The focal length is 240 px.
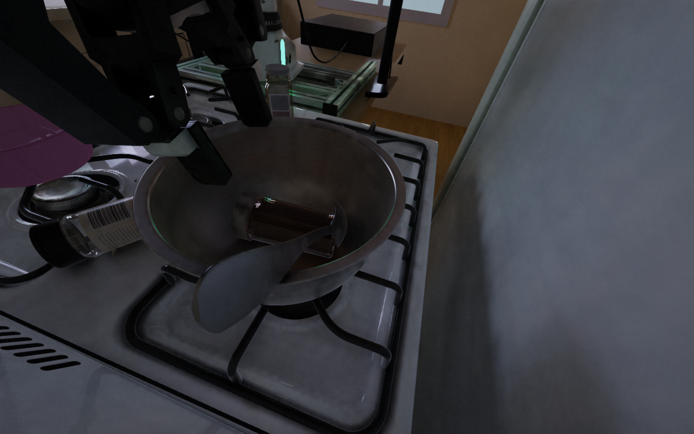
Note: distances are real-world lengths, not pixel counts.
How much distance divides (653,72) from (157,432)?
1.207ft

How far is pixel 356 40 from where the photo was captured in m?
1.104

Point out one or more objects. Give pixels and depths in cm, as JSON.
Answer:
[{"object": "spice container", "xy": [115, 225], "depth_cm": 22.7}, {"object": "stove grate", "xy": [165, 356], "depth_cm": 18.8}, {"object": "spoon", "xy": [216, 286], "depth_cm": 7.2}]

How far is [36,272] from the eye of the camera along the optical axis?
0.225 metres

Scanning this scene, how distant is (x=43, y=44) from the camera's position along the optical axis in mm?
62

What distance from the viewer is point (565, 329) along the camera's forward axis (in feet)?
0.547

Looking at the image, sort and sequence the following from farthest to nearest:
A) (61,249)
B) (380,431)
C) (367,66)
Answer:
(367,66) > (61,249) > (380,431)

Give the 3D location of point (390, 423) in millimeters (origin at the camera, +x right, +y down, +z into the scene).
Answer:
(32, 150, 175)

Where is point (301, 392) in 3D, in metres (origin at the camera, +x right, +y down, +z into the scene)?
(-0.038, 0.145, 0.199)

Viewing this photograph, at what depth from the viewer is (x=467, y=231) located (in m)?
0.414

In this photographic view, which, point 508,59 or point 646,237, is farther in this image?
point 508,59

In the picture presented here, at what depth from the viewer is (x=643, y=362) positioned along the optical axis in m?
0.118

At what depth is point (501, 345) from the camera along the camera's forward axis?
0.231 m

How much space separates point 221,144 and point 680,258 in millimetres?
299

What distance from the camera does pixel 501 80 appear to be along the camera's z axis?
0.481 meters

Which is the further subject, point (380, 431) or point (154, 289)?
point (154, 289)

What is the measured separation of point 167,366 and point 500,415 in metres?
0.275

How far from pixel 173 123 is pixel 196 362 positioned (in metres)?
0.191
